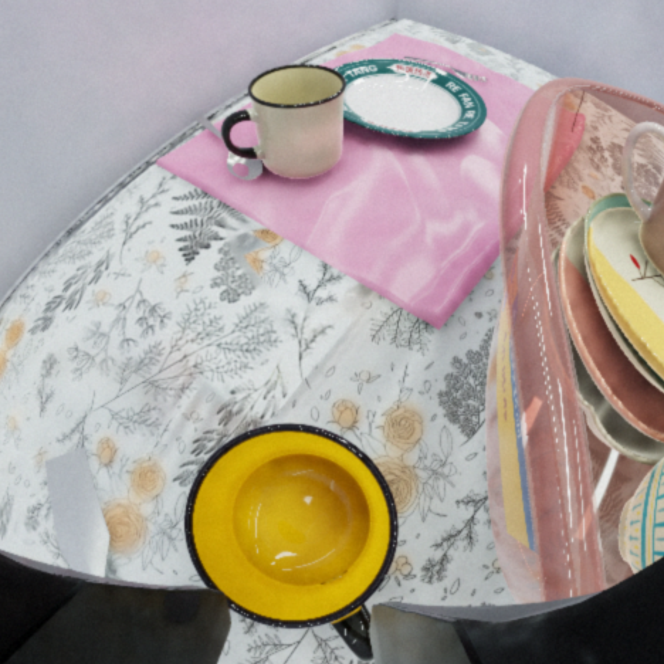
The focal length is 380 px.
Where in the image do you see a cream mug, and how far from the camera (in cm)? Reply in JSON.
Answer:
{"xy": [285, 138], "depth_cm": 28.8}

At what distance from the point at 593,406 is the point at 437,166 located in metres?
0.267

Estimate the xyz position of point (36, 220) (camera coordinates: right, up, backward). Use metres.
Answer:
(-0.310, 0.115, -0.299)

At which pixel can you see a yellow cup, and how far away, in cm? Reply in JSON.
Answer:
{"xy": [271, 551], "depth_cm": 19.9}

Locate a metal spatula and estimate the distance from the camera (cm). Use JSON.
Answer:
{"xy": [77, 512], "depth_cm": 20.4}

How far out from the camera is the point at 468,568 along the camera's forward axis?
0.653 feet

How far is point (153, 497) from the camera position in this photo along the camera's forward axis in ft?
0.713

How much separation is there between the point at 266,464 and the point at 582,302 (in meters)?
0.245

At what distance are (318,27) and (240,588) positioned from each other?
0.693m

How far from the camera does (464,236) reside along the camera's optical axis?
0.993 feet

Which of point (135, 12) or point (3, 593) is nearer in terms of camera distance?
point (3, 593)

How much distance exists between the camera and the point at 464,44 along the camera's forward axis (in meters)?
0.524

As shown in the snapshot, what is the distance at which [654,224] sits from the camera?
20.8 cm

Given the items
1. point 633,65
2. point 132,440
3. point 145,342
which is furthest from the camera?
point 633,65

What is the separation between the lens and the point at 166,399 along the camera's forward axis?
0.812 ft

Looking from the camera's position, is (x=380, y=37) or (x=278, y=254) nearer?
(x=278, y=254)

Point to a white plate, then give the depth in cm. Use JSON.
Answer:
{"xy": [366, 102], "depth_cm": 39.5}

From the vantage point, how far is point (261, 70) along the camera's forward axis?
44.8 cm

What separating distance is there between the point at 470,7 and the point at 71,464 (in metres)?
0.909

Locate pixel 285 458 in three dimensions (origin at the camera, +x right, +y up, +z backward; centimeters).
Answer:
(-2.8, -7.7, -21.9)

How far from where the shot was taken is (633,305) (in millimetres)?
198
